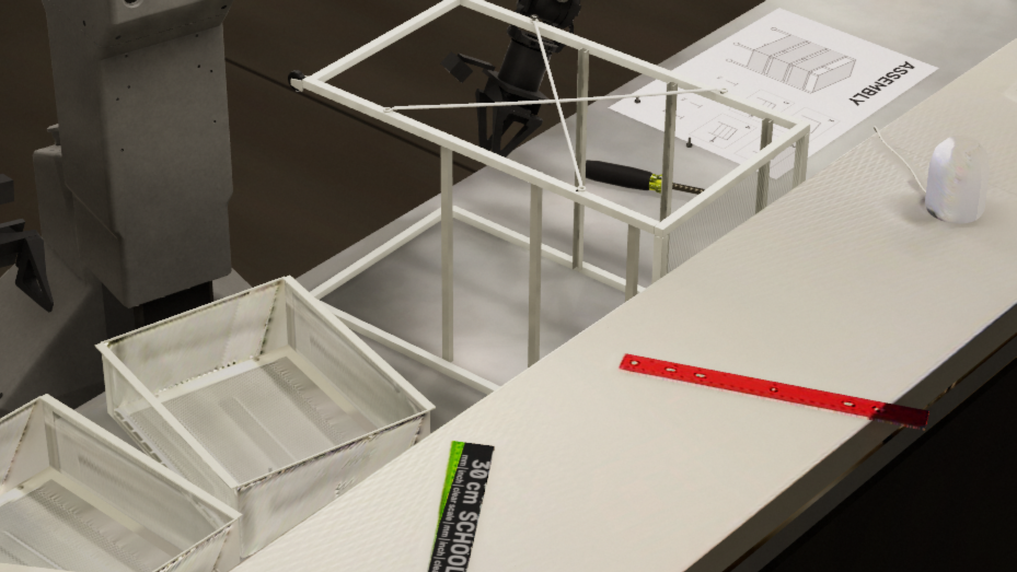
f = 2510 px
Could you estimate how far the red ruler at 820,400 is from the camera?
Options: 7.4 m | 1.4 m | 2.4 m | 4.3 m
2.4 m

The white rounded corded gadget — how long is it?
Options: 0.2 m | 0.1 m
0.1 m

